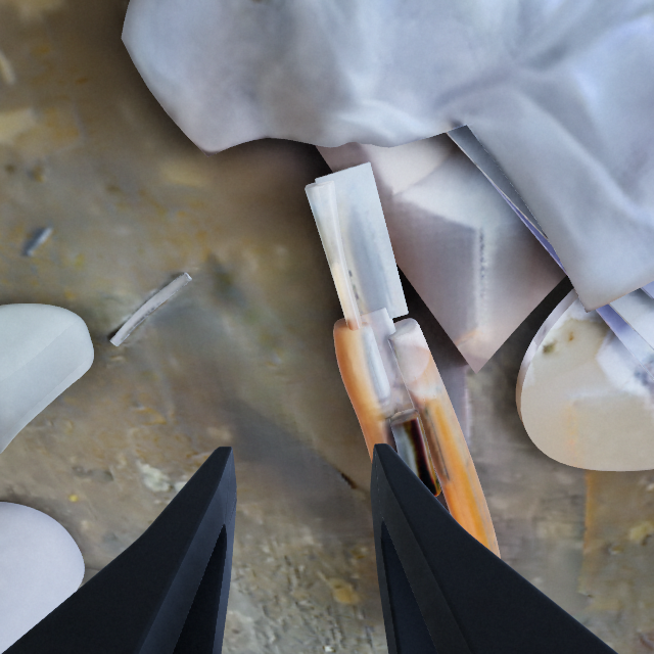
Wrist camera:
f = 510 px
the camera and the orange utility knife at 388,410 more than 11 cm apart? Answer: yes
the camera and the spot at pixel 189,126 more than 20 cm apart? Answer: no
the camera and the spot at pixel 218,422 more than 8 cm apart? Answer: yes
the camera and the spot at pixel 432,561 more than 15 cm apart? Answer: no
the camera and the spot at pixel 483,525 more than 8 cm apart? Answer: yes
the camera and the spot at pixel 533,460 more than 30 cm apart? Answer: no
